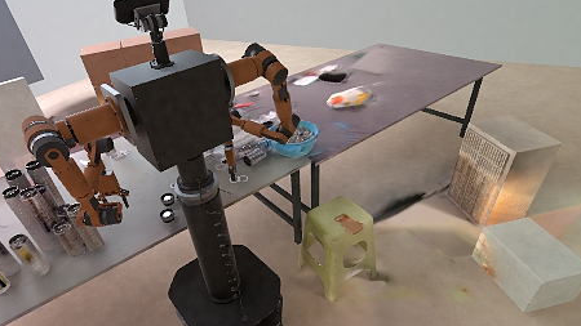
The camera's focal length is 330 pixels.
What's the distance from my viewpoint to the green plastic stool located at (327,228)? (in cm) Roughly is fine. Tell me briefly.
Estimated at 176cm.
camera to the spot at (154,157) longer than camera to the spot at (92,161)? (Y/N)
N
i need the depth for the spot at (217,92)
(in cm) Roughly is fine. Answer in a sentence.
The camera is 102cm from the spot at (217,92).
